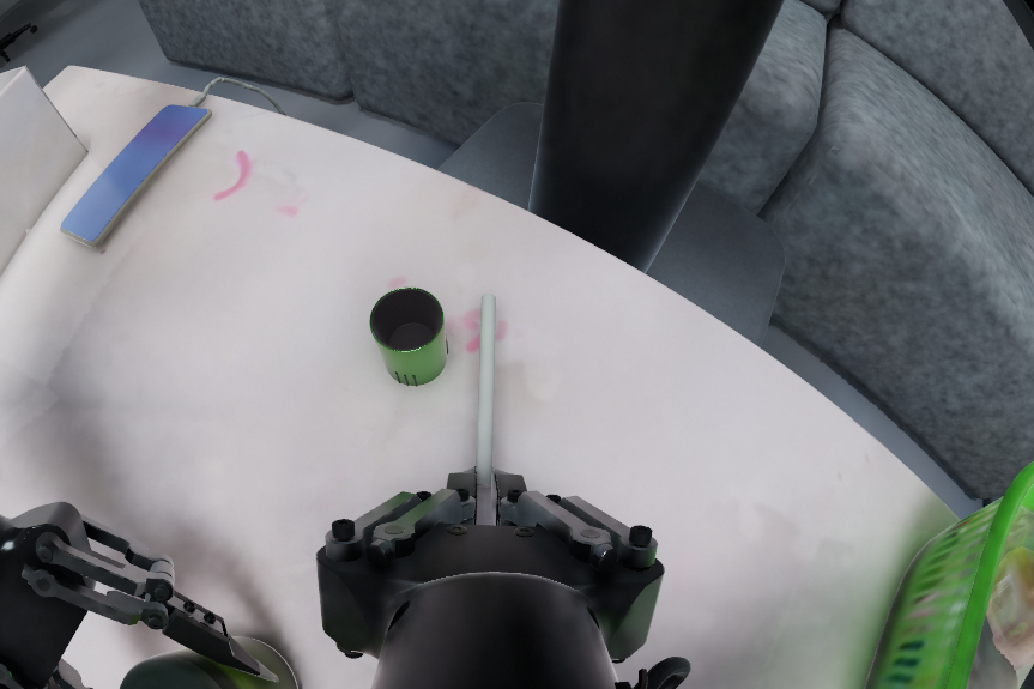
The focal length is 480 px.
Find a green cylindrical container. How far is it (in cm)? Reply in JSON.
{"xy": [398, 324], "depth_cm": 25.3}
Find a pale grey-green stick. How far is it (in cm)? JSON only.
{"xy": [485, 382], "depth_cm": 24.0}
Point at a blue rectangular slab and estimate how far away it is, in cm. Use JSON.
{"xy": [165, 127], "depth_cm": 34.1}
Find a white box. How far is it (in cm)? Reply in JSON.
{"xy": [8, 150], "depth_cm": 26.1}
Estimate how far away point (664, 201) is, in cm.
30.3
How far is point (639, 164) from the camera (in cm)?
26.8
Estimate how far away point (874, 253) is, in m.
0.494
